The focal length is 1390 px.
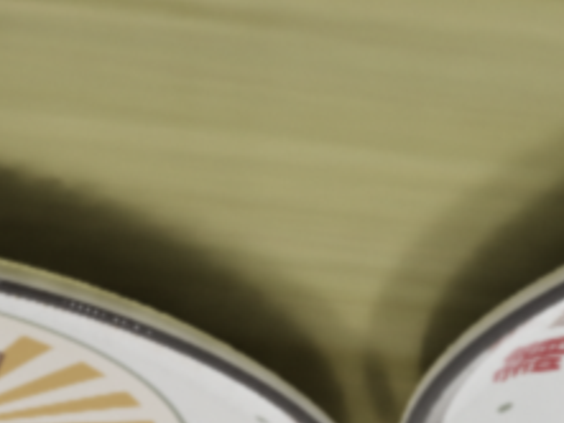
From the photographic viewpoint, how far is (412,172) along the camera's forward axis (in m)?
0.200

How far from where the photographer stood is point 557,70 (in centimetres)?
18.0

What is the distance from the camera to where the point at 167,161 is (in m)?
0.201

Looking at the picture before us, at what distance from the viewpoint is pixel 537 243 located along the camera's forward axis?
213 mm

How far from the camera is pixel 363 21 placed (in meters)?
0.175

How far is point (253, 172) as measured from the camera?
20.2 centimetres

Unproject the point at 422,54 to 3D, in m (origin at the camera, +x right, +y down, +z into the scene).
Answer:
(0.018, -0.020, 0.179)

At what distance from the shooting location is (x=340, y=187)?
0.204 m

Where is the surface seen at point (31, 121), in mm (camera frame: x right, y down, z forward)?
(-35, -13, 195)

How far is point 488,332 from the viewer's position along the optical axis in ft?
0.646

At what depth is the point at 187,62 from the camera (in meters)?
0.183

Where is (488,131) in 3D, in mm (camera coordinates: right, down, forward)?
(28, -11, 191)

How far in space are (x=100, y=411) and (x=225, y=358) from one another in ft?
0.191
